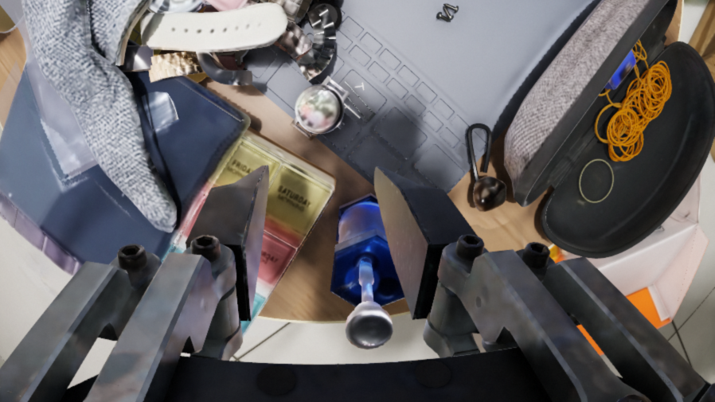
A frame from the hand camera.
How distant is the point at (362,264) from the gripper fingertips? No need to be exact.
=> The gap is 6 centimetres.
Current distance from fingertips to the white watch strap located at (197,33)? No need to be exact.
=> I estimate 11 centimetres.
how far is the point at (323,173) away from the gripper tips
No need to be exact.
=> 9 centimetres, roughly.
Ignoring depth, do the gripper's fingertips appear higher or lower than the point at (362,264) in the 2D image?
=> In the 2D image, the gripper's fingertips appear higher than the point at (362,264).
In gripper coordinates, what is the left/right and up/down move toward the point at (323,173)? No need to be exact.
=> You'd move 1 centimetre right and 4 centimetres down.
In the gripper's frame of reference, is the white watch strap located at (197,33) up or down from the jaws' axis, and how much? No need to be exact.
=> It's 4 centimetres up.
